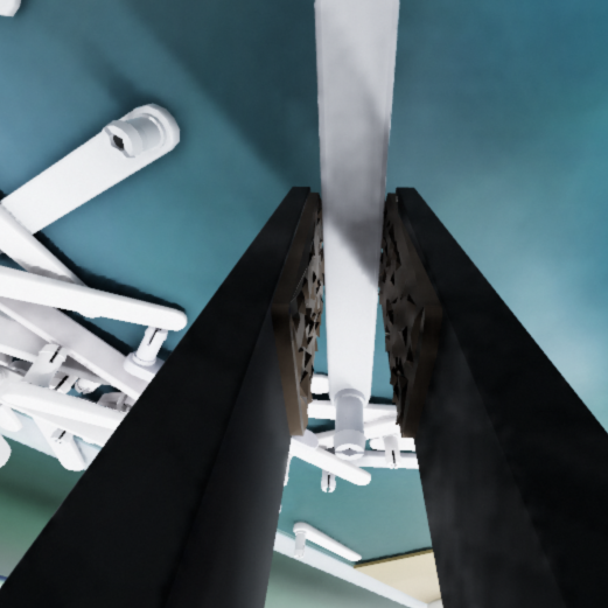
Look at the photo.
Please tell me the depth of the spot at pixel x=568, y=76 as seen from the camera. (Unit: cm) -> Roughly 9.0 centimeters
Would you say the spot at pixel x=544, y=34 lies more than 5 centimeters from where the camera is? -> Yes
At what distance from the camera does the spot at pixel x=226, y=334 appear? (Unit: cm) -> Roughly 3.2 centimeters
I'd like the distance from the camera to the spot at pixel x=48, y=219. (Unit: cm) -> Roughly 13.5 centimeters
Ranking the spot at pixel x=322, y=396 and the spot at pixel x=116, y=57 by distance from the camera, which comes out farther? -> The spot at pixel x=322, y=396
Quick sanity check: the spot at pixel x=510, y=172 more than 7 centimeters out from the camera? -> Yes
